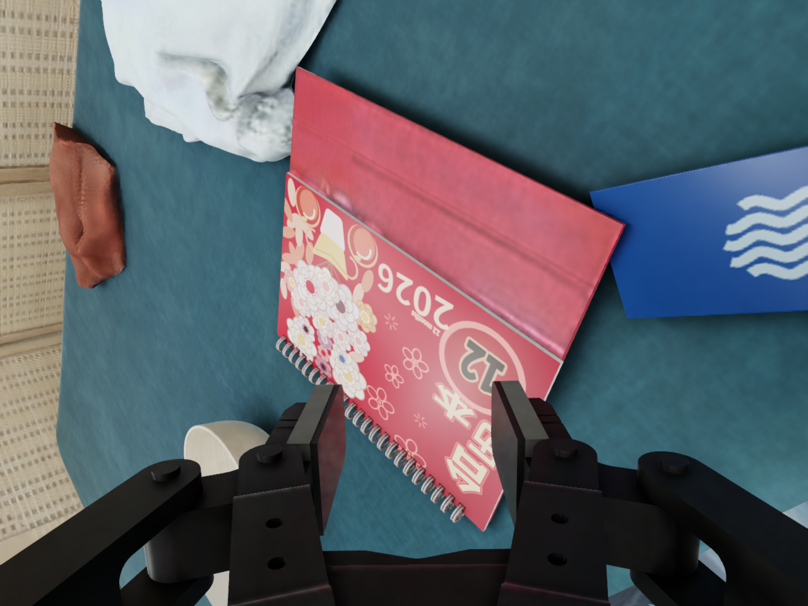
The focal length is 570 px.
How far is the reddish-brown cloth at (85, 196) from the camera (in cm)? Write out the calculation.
True size: about 18.3 cm
Endpoints: (77, 132), (97, 285)
Apparent size = sqrt((97 - 77)^2 + (285 - 132)^2) = 154 px
Distance = focal length * true size / apparent size = 570 * 18.3 / 154 = 67.7 cm
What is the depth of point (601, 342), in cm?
26.7
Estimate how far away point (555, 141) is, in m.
0.259
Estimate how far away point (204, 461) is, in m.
0.527
